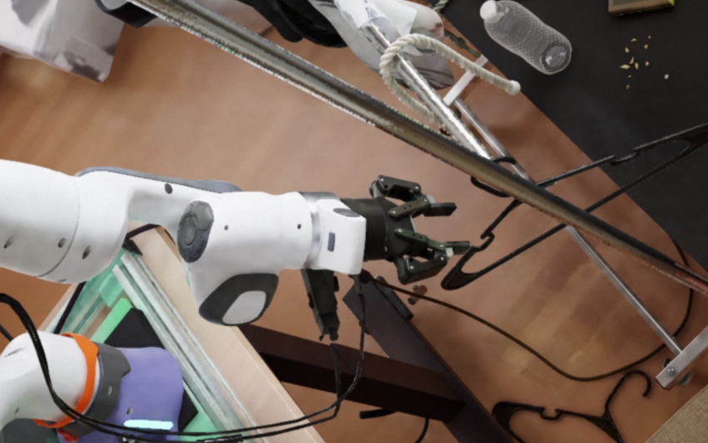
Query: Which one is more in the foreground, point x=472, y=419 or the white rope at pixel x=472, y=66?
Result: The white rope at pixel x=472, y=66
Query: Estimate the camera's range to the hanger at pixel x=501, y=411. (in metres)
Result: 2.37 m
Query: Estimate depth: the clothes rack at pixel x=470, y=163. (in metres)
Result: 1.39 m
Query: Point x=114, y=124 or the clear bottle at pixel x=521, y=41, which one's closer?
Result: The clear bottle at pixel x=521, y=41
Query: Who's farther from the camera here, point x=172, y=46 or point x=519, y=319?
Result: Point x=172, y=46
